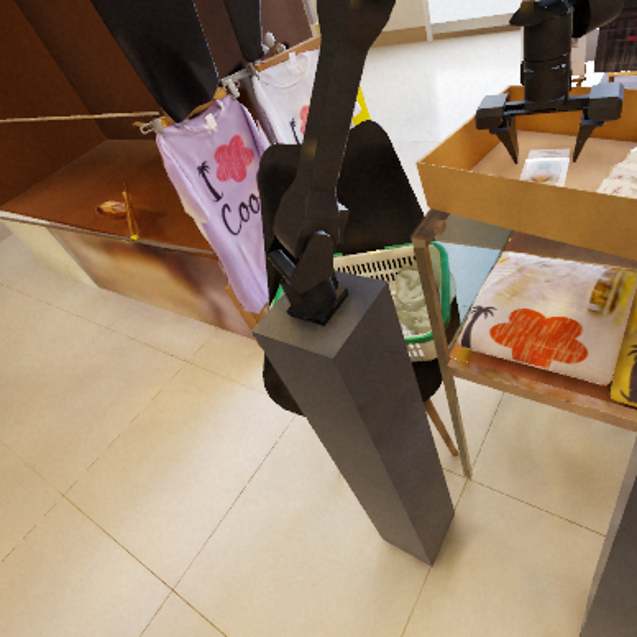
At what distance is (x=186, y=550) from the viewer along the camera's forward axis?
1.34 m

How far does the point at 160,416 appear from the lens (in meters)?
1.74

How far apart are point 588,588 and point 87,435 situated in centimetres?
167.3

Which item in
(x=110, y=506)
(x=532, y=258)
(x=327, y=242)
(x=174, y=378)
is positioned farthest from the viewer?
(x=174, y=378)

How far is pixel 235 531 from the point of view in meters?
1.33

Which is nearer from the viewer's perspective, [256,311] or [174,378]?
[256,311]

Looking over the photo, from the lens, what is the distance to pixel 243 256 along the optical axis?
1.49 metres

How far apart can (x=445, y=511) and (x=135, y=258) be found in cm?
156.0

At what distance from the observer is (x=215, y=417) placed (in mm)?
1646

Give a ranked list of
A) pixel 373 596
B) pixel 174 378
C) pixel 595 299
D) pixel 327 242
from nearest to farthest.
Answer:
pixel 327 242 < pixel 595 299 < pixel 373 596 < pixel 174 378

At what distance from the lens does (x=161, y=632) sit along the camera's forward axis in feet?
3.96

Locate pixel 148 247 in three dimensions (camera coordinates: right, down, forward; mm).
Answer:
(-647, -277, 1803)

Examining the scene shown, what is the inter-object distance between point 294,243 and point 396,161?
613 mm

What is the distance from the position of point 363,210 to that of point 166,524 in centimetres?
108.6

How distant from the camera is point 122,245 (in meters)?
1.94

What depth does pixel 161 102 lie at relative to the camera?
1.15m

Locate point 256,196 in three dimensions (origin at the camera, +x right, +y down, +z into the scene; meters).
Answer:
(-0.195, -0.395, 1.472)

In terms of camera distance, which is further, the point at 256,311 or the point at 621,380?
the point at 256,311

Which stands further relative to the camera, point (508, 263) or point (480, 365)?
point (508, 263)

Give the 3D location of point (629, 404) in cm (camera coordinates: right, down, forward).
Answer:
(48.6, 13.5, 67.4)

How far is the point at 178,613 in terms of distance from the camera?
122.6cm

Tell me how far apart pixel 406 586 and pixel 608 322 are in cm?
76.8

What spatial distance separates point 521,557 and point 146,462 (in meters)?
1.20
